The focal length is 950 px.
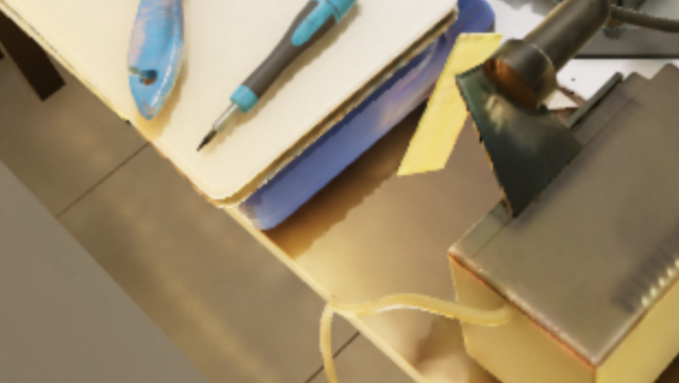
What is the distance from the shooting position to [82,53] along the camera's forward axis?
0.503 m

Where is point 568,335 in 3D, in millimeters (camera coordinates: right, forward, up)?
(78, 321, -49)

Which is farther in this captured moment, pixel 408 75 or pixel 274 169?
pixel 408 75

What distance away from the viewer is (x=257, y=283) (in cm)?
82.1

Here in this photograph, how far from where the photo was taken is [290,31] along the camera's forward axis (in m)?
0.463

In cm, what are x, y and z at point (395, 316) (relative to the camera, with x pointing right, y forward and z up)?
(2.6, 45.0, -5.9)

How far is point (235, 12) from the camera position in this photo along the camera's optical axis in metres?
0.498

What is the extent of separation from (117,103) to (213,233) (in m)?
0.387

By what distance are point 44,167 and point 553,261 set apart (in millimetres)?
703

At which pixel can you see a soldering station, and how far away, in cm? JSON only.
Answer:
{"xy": [605, 222], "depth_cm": 34.2}

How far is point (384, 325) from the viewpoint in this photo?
448 millimetres

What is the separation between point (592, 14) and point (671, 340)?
134mm

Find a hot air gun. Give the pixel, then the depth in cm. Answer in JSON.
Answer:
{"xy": [509, 66], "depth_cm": 35.7}

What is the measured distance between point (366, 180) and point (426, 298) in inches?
6.14

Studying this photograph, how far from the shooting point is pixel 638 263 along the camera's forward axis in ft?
1.085

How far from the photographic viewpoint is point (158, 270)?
848 millimetres

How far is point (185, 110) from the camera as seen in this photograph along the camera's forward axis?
1.534 ft

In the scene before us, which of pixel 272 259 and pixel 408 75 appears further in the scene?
pixel 272 259
